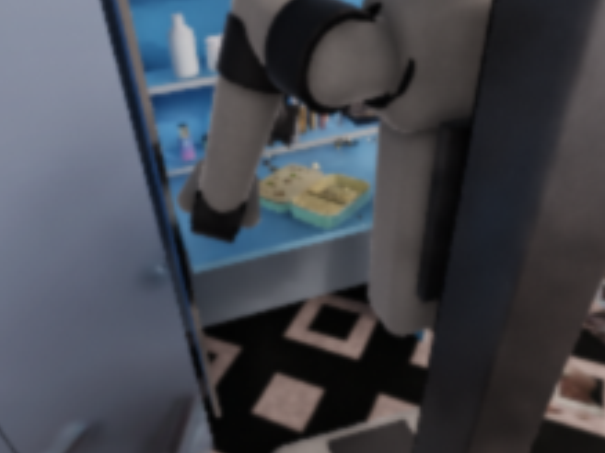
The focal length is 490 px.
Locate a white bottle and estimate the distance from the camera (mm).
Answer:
(186, 48), 1092 mm

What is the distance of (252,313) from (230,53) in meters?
1.336

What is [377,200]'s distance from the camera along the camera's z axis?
23.90 inches

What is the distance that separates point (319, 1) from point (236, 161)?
0.208 meters

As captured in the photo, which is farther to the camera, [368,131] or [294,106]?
[368,131]

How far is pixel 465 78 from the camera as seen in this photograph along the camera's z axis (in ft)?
1.602

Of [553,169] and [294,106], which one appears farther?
[294,106]

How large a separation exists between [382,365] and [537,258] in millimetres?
1190

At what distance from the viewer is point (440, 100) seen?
49.2cm

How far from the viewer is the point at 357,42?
43.8cm

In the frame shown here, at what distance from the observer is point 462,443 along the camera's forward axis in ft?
1.924

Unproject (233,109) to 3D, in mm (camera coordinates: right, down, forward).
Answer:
(-80, -127, 554)

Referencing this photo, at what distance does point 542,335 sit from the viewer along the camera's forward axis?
0.499m

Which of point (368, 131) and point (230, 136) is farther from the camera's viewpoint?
point (368, 131)

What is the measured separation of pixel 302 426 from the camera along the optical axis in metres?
1.363

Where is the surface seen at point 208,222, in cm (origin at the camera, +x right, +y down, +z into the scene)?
(-12.9, -0.3, 65.2)

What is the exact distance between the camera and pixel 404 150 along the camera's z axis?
1.703 feet

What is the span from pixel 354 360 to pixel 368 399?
0.153 m
